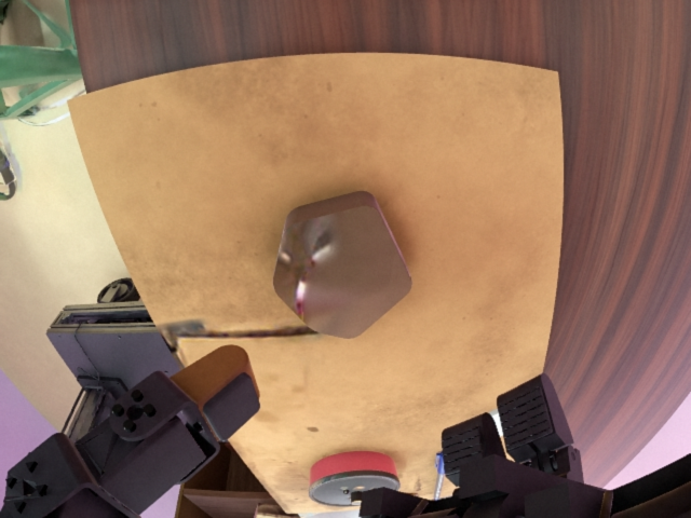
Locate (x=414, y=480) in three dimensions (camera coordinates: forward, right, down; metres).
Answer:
(0.342, 0.077, 0.248)

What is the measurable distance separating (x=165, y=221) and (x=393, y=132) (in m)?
0.12

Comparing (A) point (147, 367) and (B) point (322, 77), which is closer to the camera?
(B) point (322, 77)

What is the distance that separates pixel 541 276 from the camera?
0.20 meters

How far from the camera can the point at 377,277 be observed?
165mm

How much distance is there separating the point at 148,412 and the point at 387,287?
0.12 m

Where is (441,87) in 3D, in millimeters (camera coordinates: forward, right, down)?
(138, 41, -73)

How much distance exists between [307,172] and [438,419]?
227 mm

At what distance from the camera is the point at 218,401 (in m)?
0.10

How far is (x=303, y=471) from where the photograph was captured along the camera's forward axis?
310 millimetres

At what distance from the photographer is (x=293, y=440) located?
0.903ft

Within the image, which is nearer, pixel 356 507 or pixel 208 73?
pixel 208 73

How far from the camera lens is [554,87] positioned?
0.14 metres

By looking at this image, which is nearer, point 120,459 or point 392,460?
point 120,459

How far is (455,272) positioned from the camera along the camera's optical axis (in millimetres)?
190

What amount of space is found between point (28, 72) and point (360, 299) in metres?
0.87

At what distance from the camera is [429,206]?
168 millimetres
